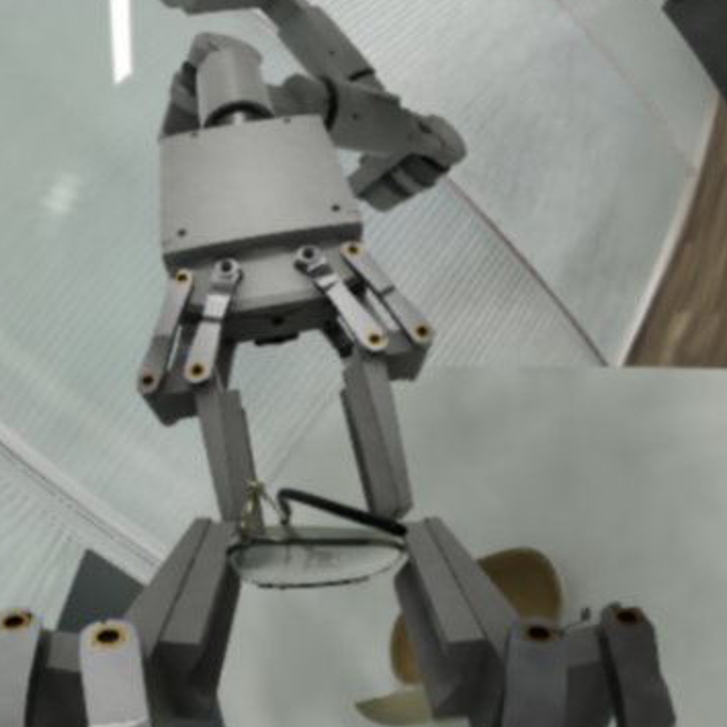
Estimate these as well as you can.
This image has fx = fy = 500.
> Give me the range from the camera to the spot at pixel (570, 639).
about 0.08 m
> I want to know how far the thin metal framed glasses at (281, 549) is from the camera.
about 0.11 m
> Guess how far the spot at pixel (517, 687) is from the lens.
about 0.06 m
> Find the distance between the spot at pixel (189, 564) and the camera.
about 0.10 m
